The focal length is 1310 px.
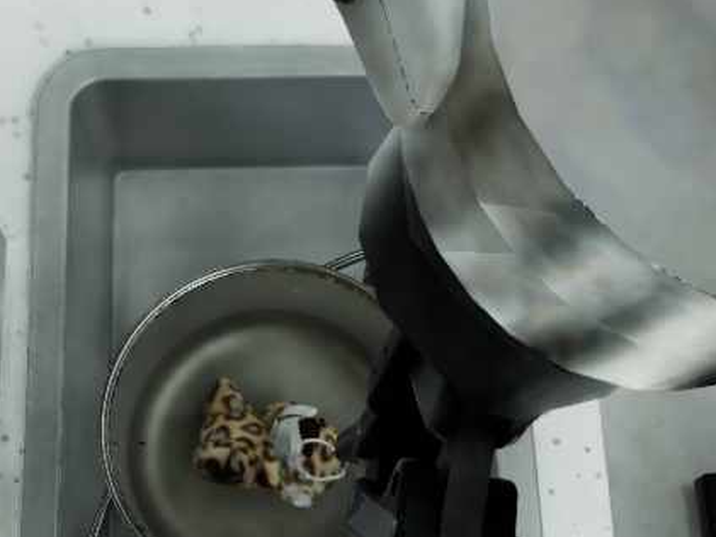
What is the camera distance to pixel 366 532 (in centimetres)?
30.4

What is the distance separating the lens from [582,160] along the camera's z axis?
16.5 cm

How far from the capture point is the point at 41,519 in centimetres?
46.4

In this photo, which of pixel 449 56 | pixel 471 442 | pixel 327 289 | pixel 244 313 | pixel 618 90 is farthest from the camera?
pixel 244 313

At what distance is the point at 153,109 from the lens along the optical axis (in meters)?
0.544

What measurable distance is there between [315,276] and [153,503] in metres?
0.117

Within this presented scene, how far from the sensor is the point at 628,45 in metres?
0.151

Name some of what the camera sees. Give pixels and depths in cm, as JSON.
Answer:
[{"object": "small plush leopard", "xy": [237, 447], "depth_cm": 50.5}]

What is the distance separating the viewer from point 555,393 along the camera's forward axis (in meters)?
0.252

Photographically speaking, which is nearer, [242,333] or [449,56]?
[449,56]

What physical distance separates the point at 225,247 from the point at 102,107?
0.082 metres

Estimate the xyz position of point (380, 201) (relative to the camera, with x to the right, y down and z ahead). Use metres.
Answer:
(0.004, -0.013, 0.254)

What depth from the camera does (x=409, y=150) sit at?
211mm

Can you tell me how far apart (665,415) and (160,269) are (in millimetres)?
631

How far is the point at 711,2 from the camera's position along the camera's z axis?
0.427ft

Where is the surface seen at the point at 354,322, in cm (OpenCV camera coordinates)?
(-0.1, 2.2, 53.6)

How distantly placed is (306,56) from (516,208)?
35.9cm

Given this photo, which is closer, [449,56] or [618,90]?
[618,90]
